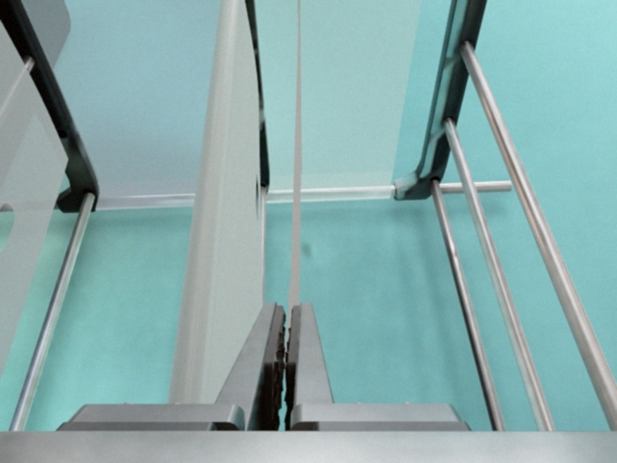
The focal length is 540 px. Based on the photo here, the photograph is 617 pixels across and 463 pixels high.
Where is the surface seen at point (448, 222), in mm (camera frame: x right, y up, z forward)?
(135, 9, 522)

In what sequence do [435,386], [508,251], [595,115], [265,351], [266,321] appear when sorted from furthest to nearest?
[595,115], [508,251], [435,386], [266,321], [265,351]

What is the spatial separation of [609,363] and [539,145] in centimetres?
28.6

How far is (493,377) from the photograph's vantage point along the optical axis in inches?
18.51

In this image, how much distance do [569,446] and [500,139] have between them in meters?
0.323

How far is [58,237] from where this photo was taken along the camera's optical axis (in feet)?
1.887

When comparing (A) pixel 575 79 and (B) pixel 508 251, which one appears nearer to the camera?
(B) pixel 508 251

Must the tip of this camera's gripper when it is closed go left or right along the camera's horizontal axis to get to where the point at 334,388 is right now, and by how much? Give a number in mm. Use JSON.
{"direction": "right", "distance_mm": 29}

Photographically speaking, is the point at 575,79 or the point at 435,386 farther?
the point at 575,79

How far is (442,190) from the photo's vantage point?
0.575 meters

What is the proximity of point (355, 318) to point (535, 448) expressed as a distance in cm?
44.5

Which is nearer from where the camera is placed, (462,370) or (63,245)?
(462,370)

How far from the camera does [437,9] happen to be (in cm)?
86.1

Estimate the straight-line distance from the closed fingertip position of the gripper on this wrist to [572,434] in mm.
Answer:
114

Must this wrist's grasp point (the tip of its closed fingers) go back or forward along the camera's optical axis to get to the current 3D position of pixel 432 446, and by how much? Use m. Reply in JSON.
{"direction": "back", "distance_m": 0.108}

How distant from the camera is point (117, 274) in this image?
544 millimetres

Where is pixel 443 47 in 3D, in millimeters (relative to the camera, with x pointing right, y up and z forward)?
(113, 154, 452)

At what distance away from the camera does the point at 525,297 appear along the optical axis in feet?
1.708

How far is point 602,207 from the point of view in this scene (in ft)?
1.943

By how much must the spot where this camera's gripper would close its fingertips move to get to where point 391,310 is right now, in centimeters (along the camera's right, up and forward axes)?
(8.6, -4.1, 33.7)

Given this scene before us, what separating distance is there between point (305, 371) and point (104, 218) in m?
0.526

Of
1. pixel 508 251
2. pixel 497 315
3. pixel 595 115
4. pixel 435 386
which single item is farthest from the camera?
pixel 595 115

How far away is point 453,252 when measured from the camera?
49.7cm

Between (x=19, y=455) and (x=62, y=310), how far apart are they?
1.630ft

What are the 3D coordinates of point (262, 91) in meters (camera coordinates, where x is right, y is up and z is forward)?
(-0.040, 0.122, 0.471)

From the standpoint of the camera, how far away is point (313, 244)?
56.5cm

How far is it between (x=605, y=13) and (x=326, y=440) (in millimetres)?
978
